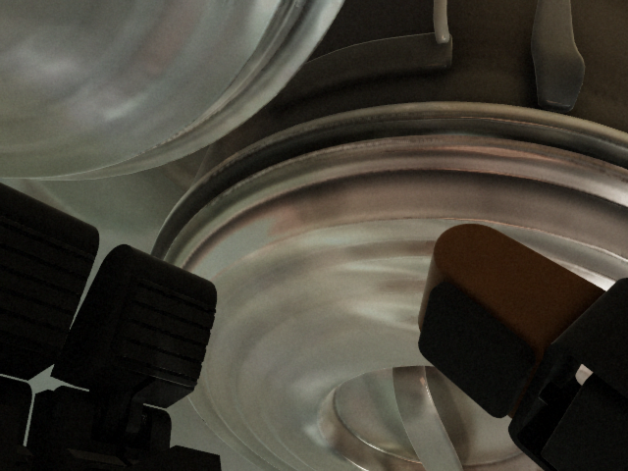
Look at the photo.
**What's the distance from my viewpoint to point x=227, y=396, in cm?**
~44.5 centimetres

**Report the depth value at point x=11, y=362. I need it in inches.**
~4.9 inches

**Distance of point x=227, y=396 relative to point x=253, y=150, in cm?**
~17.8 centimetres

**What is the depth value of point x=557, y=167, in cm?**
~30.5 centimetres

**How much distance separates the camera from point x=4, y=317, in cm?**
~11.8 centimetres

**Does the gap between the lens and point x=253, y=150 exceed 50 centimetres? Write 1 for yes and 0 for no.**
0

